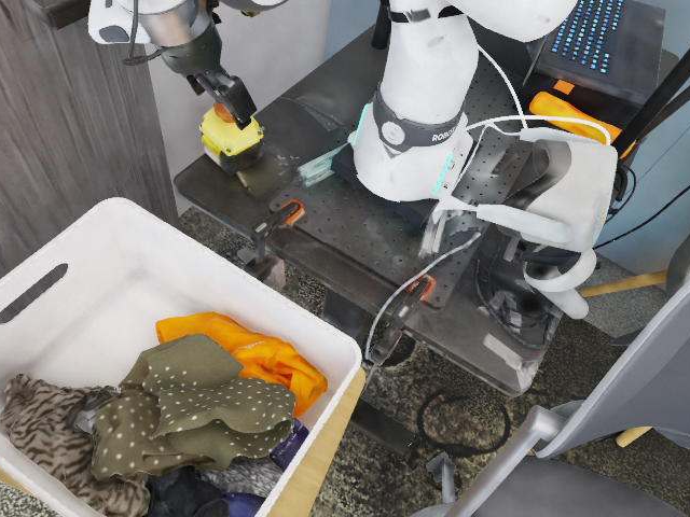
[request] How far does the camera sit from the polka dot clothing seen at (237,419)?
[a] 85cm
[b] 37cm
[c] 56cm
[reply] c
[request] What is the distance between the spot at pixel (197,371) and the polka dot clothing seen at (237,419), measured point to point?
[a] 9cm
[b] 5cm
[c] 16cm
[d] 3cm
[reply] a
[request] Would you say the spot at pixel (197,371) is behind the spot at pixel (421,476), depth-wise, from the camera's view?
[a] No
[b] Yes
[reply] a
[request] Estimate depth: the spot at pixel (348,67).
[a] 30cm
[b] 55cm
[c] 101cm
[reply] c
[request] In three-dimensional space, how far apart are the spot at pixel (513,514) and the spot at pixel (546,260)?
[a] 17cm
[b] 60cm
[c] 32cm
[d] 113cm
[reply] c
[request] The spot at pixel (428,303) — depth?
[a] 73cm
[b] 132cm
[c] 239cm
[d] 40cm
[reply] a
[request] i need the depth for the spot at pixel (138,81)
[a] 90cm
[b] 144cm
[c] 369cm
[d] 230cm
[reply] a
